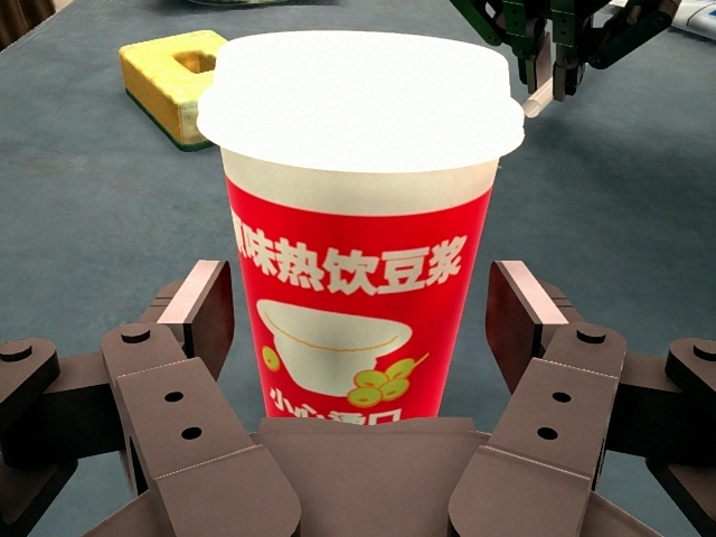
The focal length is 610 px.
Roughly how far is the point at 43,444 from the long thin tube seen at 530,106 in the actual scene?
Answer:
From the point at 43,444 to the long thin tube seen at 530,106 it is 34.9 cm.
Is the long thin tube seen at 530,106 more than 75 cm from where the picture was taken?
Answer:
nope
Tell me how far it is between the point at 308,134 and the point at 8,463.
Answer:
The straight-line distance between the point at 308,134 and the point at 8,463 is 7.9 cm.
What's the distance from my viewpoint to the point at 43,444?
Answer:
The range from the camera to the point at 43,444 is 10.3 cm.
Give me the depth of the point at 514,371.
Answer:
The point at 514,371 appears at a camera distance of 13.0 cm.
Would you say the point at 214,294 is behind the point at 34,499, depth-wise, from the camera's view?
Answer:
yep
